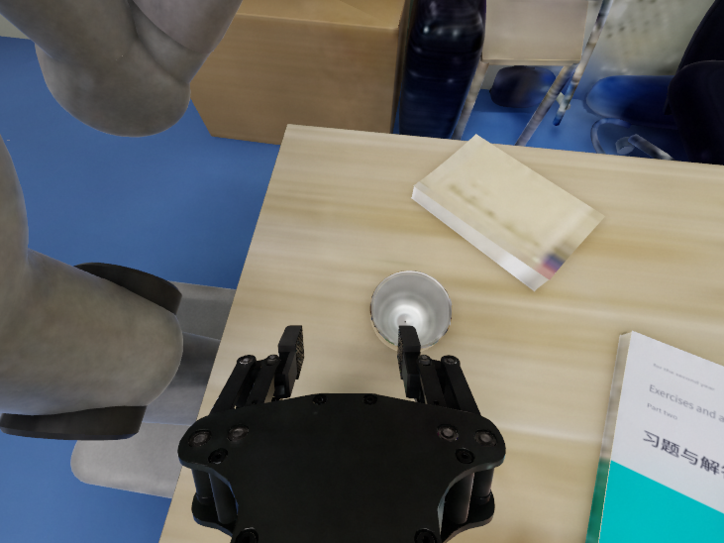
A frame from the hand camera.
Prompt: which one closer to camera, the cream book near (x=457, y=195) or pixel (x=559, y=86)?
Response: the cream book near (x=457, y=195)

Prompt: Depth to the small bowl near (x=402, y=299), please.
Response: 373 mm

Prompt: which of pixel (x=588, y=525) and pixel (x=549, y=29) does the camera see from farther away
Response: pixel (x=549, y=29)

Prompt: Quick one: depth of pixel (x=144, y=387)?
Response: 306 mm

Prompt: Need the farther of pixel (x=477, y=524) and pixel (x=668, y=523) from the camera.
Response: pixel (x=668, y=523)

